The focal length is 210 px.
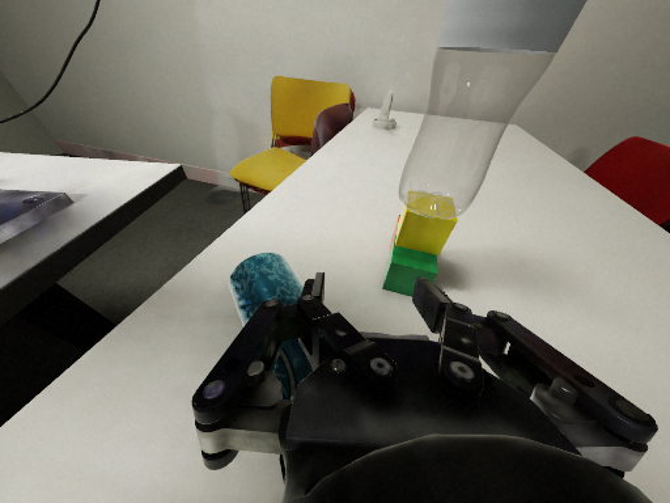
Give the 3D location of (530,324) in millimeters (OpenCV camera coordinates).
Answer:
(222, 82, 237)

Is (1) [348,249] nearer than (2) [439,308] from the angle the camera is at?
No

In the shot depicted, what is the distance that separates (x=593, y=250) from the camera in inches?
13.31

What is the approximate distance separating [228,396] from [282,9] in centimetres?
165.0

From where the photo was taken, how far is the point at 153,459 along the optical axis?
0.479ft

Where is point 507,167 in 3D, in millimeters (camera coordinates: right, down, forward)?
(492, -241, 596)

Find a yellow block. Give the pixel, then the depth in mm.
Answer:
[429,241], 229 mm

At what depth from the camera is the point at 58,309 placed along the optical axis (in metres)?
0.348

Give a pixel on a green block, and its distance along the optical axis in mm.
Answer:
(401, 262), 228 mm

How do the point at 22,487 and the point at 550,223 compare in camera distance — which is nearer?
the point at 22,487

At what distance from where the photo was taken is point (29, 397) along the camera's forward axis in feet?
2.206

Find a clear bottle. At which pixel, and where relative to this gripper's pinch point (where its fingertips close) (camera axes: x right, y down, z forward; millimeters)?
[496, 80], offset (72, -129, -40)

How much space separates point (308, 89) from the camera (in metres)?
1.080

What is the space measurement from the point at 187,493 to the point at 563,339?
0.359 metres

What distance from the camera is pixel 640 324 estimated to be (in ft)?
0.798

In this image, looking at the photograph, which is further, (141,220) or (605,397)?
(141,220)

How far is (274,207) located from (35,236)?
316mm

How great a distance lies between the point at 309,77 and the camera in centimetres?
122.5

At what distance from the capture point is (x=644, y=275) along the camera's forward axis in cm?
30.2

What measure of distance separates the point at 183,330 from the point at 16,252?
0.261 metres
